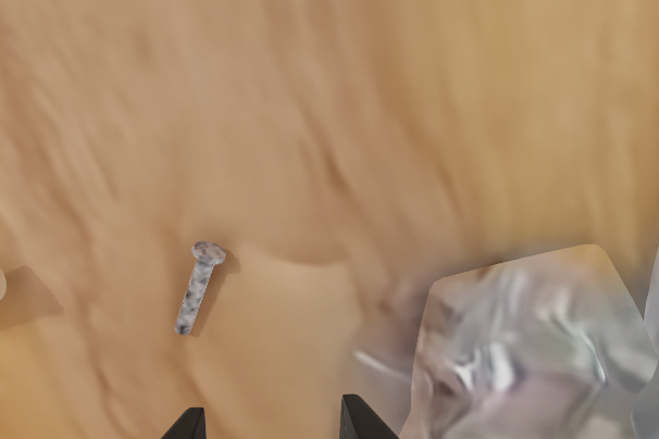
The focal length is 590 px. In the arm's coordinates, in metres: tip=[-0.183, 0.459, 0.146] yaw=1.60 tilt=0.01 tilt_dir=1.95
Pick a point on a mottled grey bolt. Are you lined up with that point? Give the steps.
Mottled grey bolt: at (188, 309)
Spot straight below the gripper: (272, 287)
Error right in the picture ≈ -0.021 m
Error up in the picture ≈ -0.003 m
Picture right, in the arm's axes = (cos(yaw), sin(yaw)) = (cos(1.60), sin(1.60)) = (-0.029, 1.000)
Picture up, in the arm's axes = (-sin(yaw), cos(yaw)) = (-1.000, -0.029)
Move = error right × picture right + error up × picture up = -0.021 × (-0.029, 1.000) + (-0.003) × (-1.000, -0.029) = (0.004, -0.021) m
Goal = tip + move = (-0.183, 0.459) + (0.004, -0.021) = (-0.179, 0.438) m
Distance to move = √(0.004² + (-0.021)²) = 0.021 m
Lined up (within 0.02 m)? 0.021 ≥ 0.02, so no
